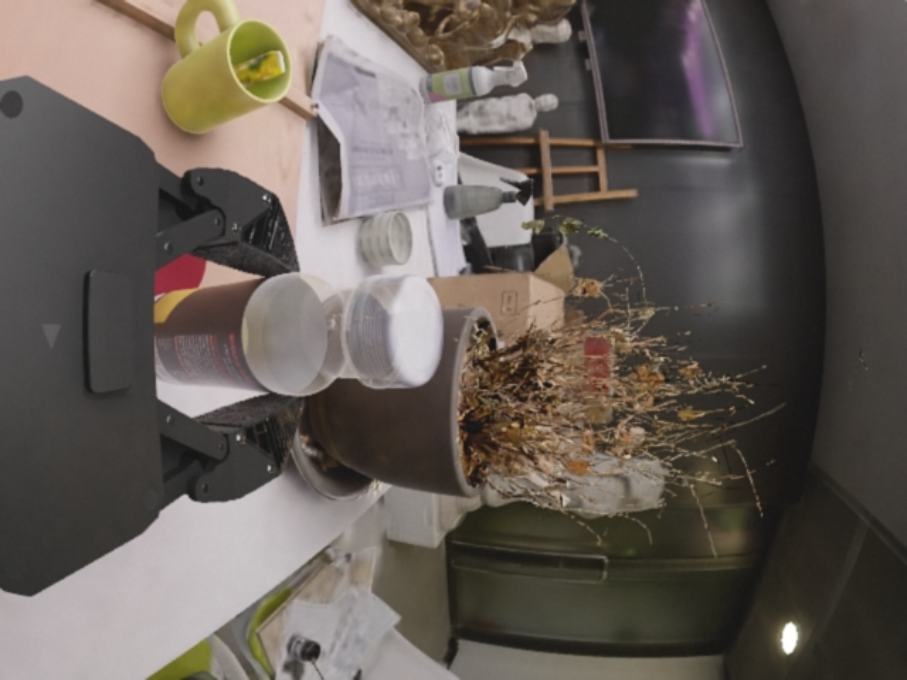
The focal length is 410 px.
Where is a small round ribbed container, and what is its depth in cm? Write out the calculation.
Position in the image: (394, 247)
Edge pixels: (382, 212), (387, 266)
Apparent size = √((387 - 382)² + (266 - 212)²) = 54 px
Physical size ≈ 8.1 cm
Depth = focal length × physical size / apparent size = 410 × 8.1 / 54 = 61.5 cm
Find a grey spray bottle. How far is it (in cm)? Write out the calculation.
Position in the image: (462, 197)
Edge pixels: (443, 201), (503, 201)
Apparent size = 503 - 443 = 60 px
Physical size ≈ 13.7 cm
Depth = focal length × physical size / apparent size = 410 × 13.7 / 60 = 93.6 cm
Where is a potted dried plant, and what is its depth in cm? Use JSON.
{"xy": [425, 429], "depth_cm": 38.4}
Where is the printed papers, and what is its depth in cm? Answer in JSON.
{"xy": [394, 163], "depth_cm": 64.4}
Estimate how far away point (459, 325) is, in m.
0.42
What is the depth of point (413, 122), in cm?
73.1
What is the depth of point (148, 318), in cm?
6.6
